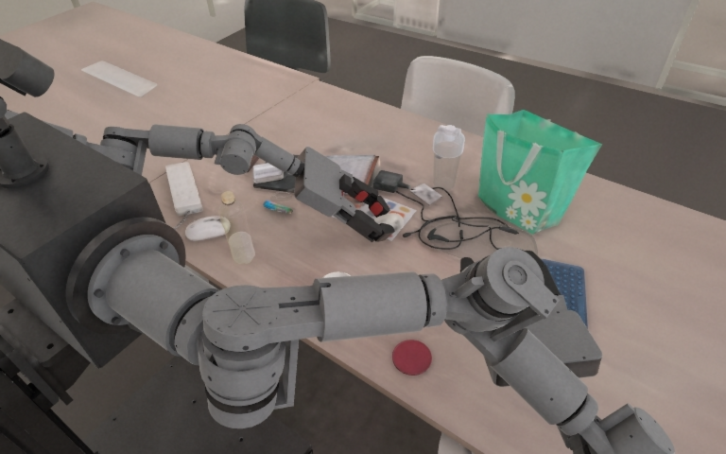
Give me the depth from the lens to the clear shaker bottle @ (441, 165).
Close to 1.46 metres.
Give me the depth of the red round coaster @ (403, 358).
Close to 1.11 metres.
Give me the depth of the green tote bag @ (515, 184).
Close to 1.35 metres.
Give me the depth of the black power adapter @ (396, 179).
Close to 1.53 metres.
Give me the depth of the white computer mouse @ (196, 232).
Close to 1.39 metres.
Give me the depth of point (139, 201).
Close to 0.68 metres.
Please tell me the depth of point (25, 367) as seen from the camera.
Point (25, 367) sits about 0.73 metres away.
